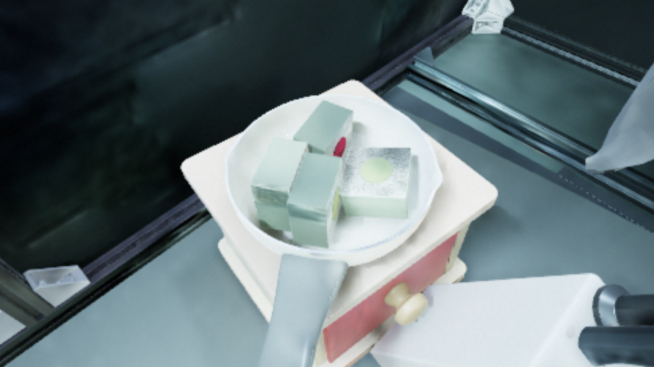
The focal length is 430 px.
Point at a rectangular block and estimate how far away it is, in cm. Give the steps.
Position in the image: (272, 206)
Edges: (266, 228), (284, 138)
Span in the image = sqrt((284 - 266)**2 + (228 - 138)**2) = 92 px
Real span ~ 5.1 cm
Depth = focal length * real span / span in the image = 430 * 5.1 / 92 = 23.8 cm
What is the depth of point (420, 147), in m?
0.261
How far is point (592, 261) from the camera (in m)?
0.360
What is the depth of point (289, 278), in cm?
20.3
